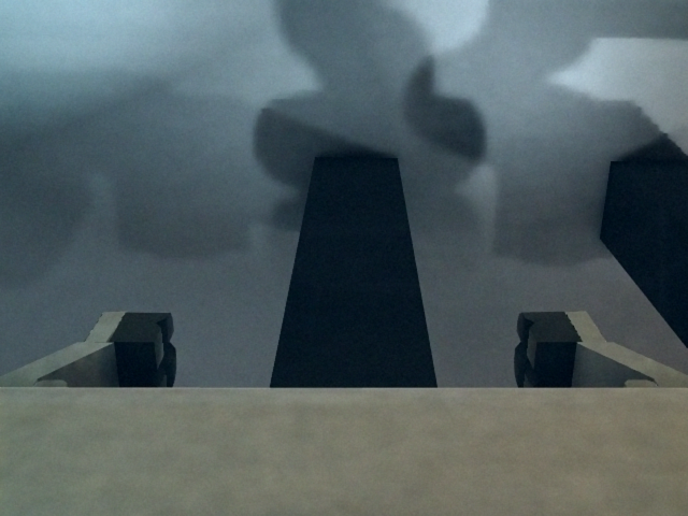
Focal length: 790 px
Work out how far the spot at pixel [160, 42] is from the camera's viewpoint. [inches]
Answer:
roughly 49.9 in
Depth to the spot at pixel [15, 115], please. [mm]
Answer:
roughly 1318 mm
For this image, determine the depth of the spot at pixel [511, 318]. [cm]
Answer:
roughly 144.5 cm
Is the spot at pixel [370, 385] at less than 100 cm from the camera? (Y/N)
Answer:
Y
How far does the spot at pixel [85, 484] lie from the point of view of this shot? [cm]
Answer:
roughly 10.5 cm
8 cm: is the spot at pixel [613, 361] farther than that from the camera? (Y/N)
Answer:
Y
